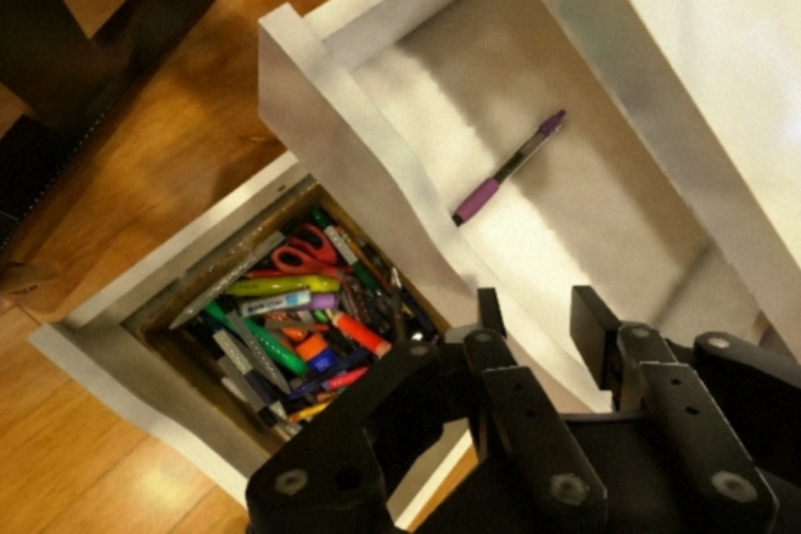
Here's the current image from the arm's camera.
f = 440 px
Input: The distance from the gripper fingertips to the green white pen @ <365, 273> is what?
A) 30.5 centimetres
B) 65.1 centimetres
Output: A
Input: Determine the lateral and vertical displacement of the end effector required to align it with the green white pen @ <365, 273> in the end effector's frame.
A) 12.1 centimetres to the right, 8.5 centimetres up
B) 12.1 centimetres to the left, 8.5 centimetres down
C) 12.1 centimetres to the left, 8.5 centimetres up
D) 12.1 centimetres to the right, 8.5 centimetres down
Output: B
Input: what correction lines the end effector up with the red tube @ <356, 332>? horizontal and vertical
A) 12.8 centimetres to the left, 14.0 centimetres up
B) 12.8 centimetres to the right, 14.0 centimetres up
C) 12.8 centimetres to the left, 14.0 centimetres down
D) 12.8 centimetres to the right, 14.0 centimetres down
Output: C
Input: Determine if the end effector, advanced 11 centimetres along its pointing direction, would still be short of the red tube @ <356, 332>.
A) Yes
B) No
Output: A
